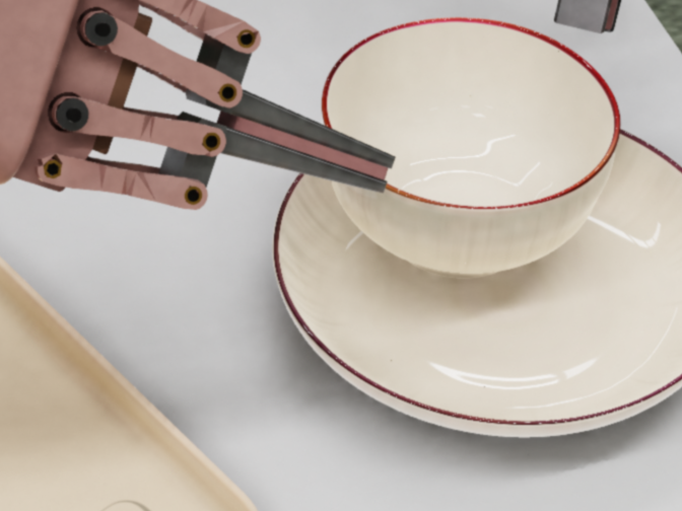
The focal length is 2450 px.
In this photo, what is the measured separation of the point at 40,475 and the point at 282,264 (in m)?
0.126

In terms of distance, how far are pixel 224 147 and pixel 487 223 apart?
5.89 inches

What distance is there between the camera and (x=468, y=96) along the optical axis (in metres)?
1.005

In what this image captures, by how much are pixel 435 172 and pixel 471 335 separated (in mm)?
83

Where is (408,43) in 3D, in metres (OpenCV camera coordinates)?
(0.027, -0.086, 0.988)

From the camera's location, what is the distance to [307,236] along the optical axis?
97.2 cm

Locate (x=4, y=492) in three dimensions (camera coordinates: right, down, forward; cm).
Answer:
(-12.1, 8.6, 88.7)

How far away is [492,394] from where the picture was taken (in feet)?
3.045

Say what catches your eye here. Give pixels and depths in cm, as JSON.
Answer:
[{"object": "white bowl", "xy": [498, 198], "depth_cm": 99.1}]

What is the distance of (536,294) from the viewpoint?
968mm

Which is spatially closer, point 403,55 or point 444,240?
point 444,240

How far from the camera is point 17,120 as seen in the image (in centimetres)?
76.1

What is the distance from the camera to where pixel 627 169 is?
1.005 metres

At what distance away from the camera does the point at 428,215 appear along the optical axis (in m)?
0.912

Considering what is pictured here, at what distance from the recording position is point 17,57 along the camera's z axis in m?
0.758

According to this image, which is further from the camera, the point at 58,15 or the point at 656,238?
the point at 656,238

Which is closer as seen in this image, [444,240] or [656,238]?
[444,240]

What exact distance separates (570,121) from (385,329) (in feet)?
0.387
